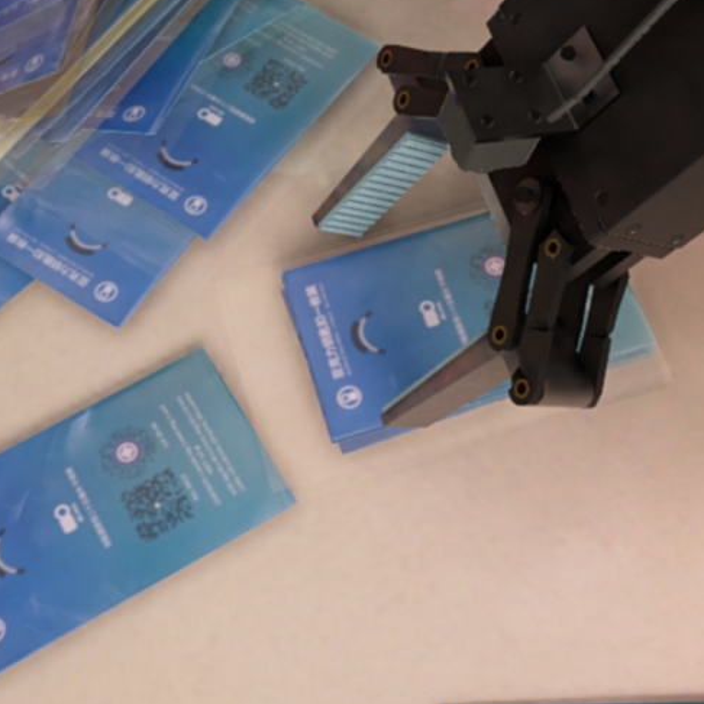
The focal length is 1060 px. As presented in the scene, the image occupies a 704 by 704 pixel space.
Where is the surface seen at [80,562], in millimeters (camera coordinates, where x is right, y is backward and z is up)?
(-104, -403, -81)

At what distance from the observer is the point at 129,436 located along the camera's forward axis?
427 millimetres

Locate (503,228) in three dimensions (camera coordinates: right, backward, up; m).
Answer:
(0.051, -0.359, 0.042)

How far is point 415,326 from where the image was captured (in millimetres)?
437

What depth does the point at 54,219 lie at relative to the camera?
0.470 m

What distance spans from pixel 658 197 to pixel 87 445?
0.791 feet

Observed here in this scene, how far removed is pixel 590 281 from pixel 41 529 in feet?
0.744

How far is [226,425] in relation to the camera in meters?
0.429

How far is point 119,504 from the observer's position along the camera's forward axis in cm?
41.4

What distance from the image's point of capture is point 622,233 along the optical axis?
0.322m

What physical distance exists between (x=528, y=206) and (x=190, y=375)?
166 mm

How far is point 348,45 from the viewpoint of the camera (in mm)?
513

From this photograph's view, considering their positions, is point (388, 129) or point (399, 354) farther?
point (399, 354)

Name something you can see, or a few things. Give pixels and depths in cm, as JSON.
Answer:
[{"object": "blue card", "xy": [25, 248], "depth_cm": 46.3}]

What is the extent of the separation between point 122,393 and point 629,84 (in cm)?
23.3

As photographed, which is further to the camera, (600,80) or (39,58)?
(39,58)

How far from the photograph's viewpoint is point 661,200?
31.1cm

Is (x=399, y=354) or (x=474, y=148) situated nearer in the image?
(x=474, y=148)
